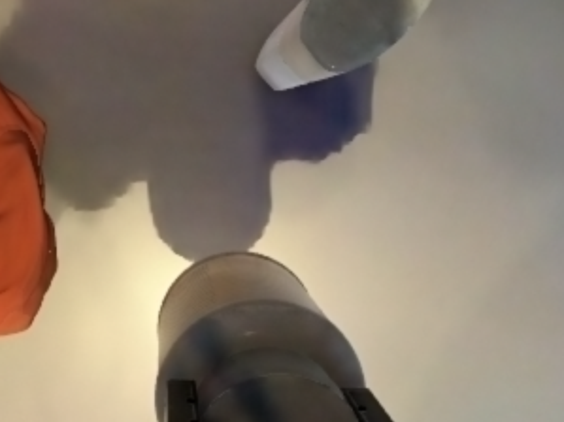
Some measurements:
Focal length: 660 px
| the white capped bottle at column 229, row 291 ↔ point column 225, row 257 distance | 43mm |
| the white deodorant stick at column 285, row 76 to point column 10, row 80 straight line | 137mm |
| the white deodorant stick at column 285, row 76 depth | 281mm |
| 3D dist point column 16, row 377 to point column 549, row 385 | 287mm |
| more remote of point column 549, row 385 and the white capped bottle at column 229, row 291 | point column 549, row 385 |
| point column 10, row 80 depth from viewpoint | 314mm |
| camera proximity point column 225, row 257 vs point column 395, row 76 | point column 225, row 257 |
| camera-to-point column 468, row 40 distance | 348mm |
